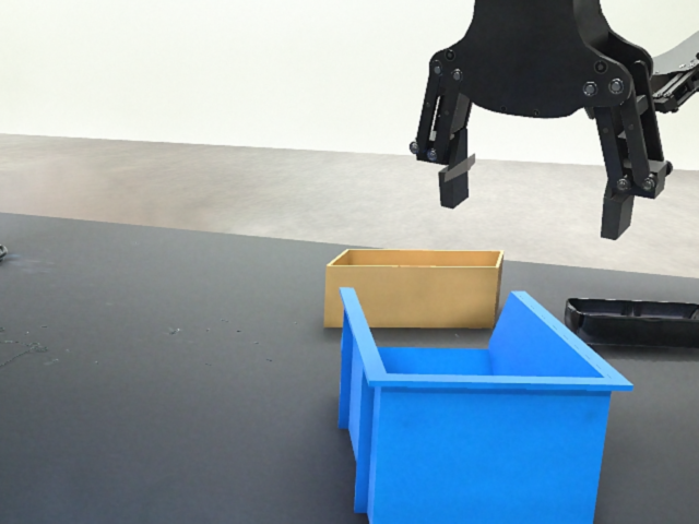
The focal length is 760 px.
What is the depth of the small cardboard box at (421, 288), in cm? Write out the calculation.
Real size ≈ 14.4 cm
Edges: (325, 287), (500, 289)
Size in pixels = sqrt((500 - 325)^2 + (289 - 287)^2) = 175 px
Distance = focal length * real size / size in pixels = 760 * 14.4 / 175 = 62.5 cm
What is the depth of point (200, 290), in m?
0.72
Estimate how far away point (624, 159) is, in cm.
32.1
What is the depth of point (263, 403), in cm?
47.9
